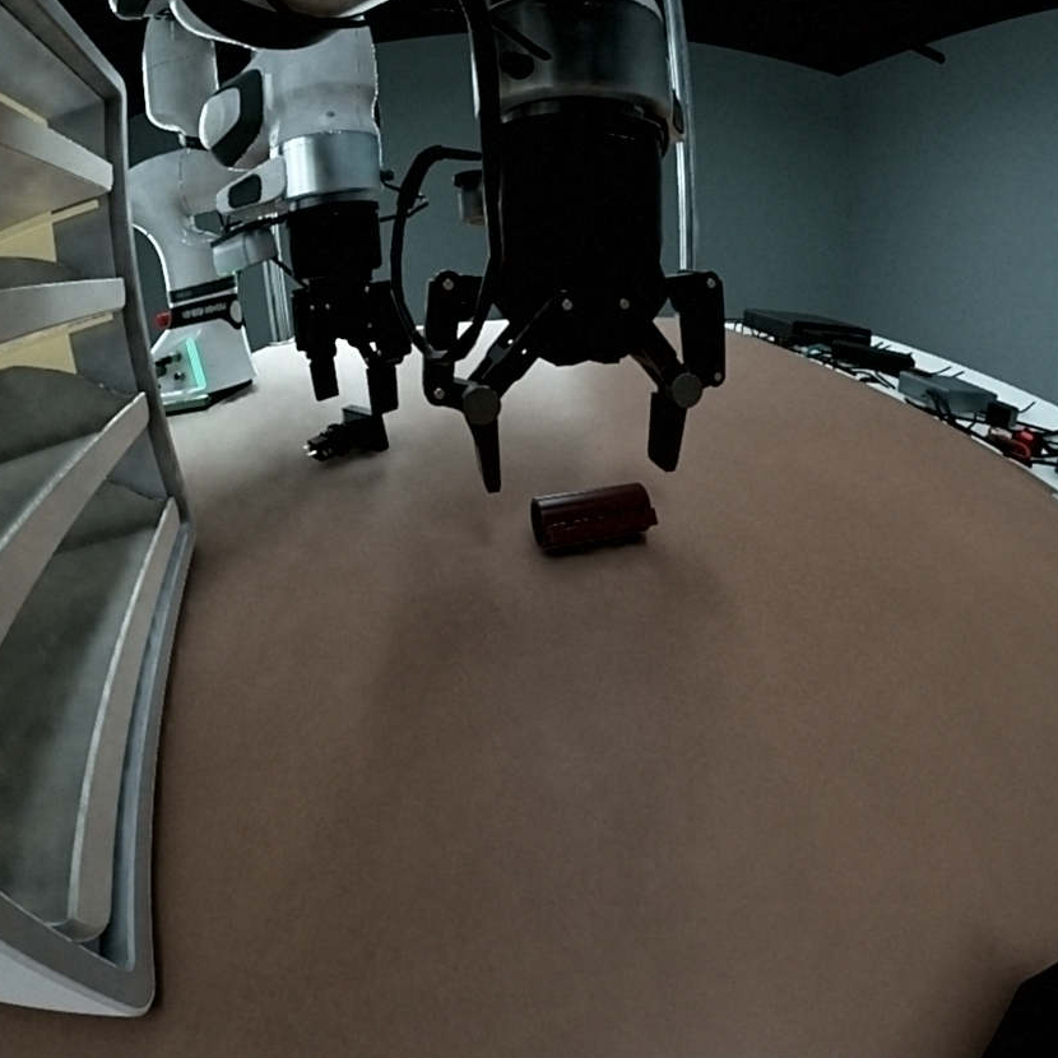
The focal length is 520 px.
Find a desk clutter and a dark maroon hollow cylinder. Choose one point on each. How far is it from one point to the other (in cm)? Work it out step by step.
Desk clutter: pixel (946, 394), depth ≈ 51.8 cm
Dark maroon hollow cylinder: pixel (618, 510), depth ≈ 26.9 cm
Gap in the image plane ≈ 57.0 cm
Depth gap = 51.8 − 26.9 = 24.9 cm
Straight-line distance = √(gap in the image plane² + depth gap²) = √(57.0² + 24.9²) = 62.2 cm
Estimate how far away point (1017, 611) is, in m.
0.180
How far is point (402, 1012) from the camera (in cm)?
8.3
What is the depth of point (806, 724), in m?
0.155
